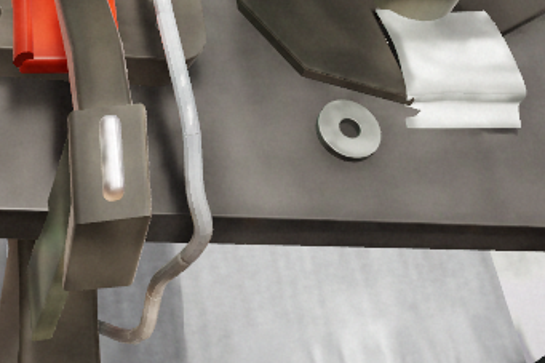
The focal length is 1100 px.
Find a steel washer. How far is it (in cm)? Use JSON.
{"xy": [366, 119], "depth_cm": 33.4}
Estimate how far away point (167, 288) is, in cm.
125.1
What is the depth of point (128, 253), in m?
0.256
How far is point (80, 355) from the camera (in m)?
0.318
